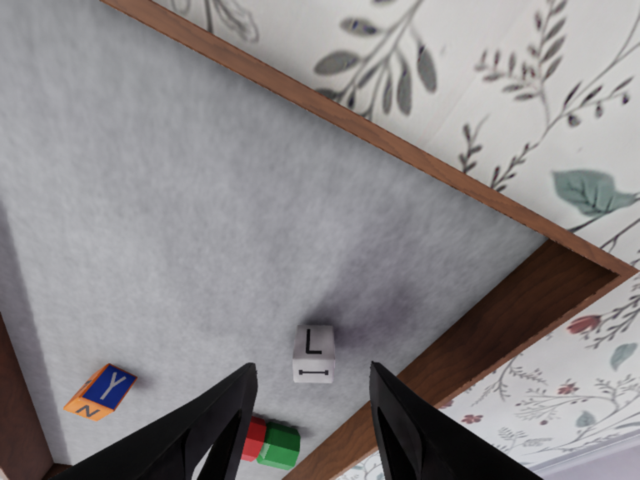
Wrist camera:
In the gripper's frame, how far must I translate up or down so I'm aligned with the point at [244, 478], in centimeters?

It's 22 centimeters down in the gripper's frame.

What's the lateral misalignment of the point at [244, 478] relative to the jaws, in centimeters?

Best guess: 8 centimeters left.

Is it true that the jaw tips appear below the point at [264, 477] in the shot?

No.

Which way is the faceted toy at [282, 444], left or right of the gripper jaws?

Left for the faceted toy at [282, 444].

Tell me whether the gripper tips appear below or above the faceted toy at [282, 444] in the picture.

The gripper tips appear above the faceted toy at [282, 444] in the picture.

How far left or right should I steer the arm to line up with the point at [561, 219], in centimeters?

Should be 11 centimeters right.

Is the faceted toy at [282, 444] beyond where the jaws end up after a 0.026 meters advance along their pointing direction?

yes

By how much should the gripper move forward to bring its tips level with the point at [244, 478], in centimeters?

11 centimeters forward.

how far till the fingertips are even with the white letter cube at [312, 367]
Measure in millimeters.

6 millimeters in the pointing direction.

